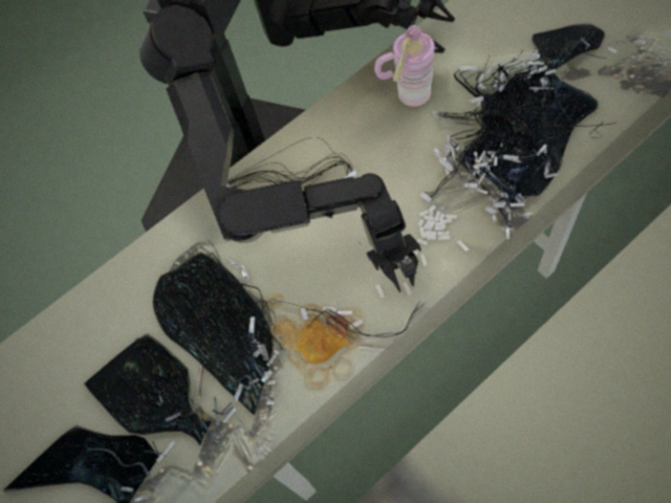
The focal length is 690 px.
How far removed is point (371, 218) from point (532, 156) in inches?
16.17

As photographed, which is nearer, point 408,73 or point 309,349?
point 309,349

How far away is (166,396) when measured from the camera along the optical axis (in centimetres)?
141.3

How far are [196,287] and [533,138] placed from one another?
813 millimetres

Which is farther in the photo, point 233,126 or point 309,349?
point 233,126

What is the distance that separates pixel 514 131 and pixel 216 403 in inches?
34.85

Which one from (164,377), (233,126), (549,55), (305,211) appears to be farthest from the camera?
(233,126)

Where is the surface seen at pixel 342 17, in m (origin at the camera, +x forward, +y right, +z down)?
(1.742, 0.017, -0.590)

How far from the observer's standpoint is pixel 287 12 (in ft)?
5.922

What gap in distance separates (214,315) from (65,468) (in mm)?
417

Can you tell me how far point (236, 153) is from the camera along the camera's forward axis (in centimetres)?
198.3

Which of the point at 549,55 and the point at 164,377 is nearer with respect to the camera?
the point at 164,377

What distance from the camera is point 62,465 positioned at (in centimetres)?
138.8

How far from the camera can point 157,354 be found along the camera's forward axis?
1.461 m

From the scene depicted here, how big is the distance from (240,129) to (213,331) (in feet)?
2.584

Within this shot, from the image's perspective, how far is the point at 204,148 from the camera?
4.393 feet

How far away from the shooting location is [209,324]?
4.832 feet

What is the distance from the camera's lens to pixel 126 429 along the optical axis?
1.389m

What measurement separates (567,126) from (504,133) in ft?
0.455

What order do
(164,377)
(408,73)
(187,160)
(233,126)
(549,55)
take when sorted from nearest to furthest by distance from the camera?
(164,377) → (408,73) → (549,55) → (233,126) → (187,160)

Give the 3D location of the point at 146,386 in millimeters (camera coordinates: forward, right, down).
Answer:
(1425, -388, 276)

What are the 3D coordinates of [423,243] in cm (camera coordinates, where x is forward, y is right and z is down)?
(152.5, 19.3, -1.7)

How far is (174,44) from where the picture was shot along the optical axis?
4.346 ft
